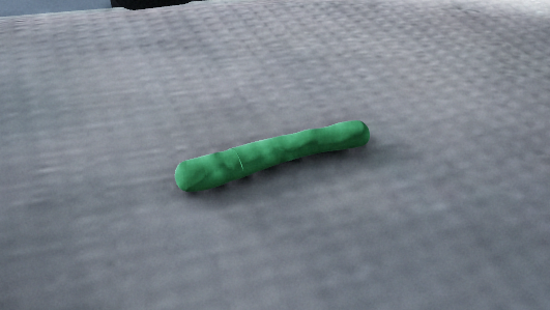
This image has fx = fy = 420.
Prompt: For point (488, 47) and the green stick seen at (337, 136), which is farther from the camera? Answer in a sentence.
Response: My answer is point (488, 47).

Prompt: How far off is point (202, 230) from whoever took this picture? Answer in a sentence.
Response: It's roughly 160 millimetres from the lens.

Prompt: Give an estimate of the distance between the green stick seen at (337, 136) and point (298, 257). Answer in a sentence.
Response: That's roughly 58 millimetres.

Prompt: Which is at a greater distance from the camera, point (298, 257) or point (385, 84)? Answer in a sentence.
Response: Point (385, 84) is deeper.

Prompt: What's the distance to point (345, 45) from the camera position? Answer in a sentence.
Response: I'd estimate 260 millimetres.

